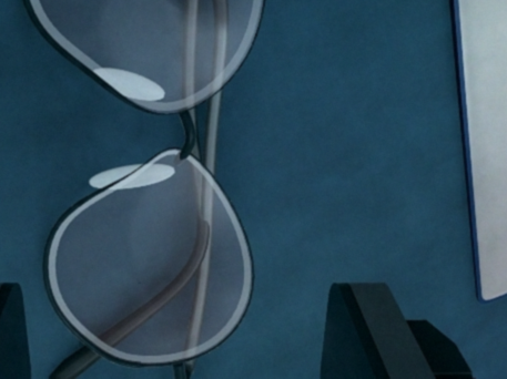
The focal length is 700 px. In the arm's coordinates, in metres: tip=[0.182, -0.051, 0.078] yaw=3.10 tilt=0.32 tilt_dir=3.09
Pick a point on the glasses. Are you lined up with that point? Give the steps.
Glasses: at (170, 310)
Going straight down, the gripper lands at: (83, 168)
Offset right in the picture ≈ 0.015 m
Offset up in the picture ≈ -0.031 m
Picture right, in the arm's axes = (cos(yaw), sin(yaw)) = (cos(3.10), sin(3.10)) = (-0.999, 0.042)
Picture up, in the arm's axes = (-sin(yaw), cos(yaw)) = (-0.042, -0.999)
Move = offset right · picture right + offset up · picture up = 0.015 · (-0.999, 0.042) + (-0.031) · (-0.042, -0.999) = (-0.014, 0.032) m
New position = tip + move = (0.182, -0.051) + (-0.014, 0.032) = (0.168, -0.019) m
Length of the move = √((-0.014)² + 0.032²) = 0.035 m
Lined up (within 0.02 m)? 0.035 ≥ 0.02, so no
